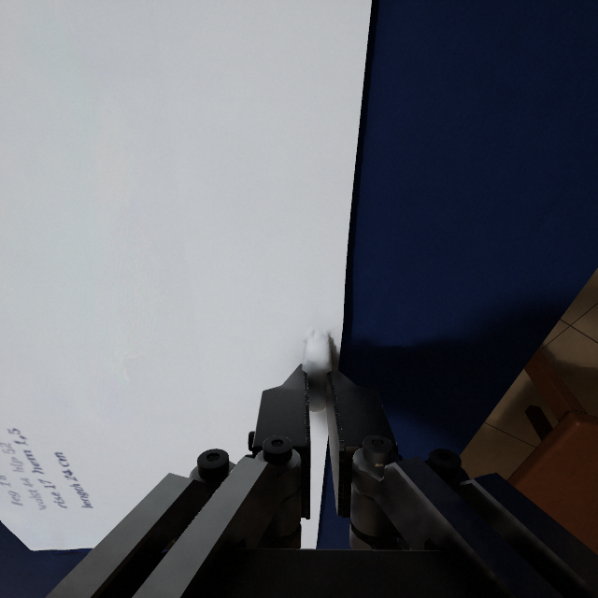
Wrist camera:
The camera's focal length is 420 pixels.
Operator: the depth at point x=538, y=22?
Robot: 0.105 meters
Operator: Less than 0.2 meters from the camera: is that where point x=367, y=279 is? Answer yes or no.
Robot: yes
